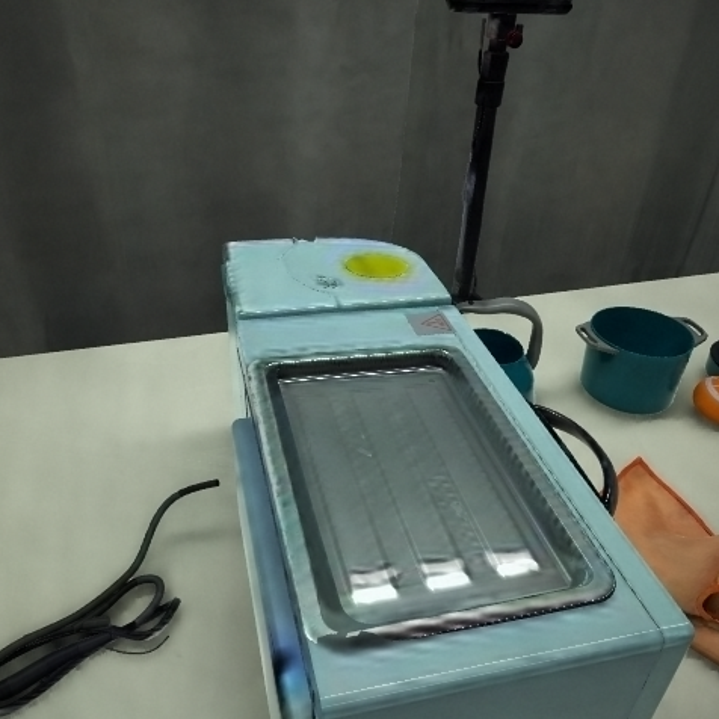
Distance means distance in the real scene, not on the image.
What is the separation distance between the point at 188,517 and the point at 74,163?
590 mm

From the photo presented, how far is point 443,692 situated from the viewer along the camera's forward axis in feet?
0.919

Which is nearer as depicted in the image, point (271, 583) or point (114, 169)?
point (271, 583)

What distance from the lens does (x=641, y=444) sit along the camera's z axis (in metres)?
0.739

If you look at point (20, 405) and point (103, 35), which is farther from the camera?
point (103, 35)

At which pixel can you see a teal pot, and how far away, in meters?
(620, 369), 0.757 meters

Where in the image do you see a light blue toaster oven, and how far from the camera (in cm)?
(530, 701), 30.3 cm

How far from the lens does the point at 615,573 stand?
0.332 m

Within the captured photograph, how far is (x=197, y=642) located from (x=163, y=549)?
3.99 inches

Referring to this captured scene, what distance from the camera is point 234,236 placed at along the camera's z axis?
104.0 cm

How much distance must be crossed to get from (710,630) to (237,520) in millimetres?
401

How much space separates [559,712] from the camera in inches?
12.41

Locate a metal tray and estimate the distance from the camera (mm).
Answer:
[396,502], 377 mm

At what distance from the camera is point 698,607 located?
0.535m

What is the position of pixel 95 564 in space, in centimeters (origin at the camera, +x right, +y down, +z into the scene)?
(-22.2, 17.2, 57.7)

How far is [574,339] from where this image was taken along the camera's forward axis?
922mm

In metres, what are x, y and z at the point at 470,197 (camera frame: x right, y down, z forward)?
(0.147, -0.215, 0.914)

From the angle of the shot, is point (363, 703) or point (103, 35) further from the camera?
point (103, 35)

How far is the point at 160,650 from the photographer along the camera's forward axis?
51.2 cm

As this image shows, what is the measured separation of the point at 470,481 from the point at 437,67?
0.712m
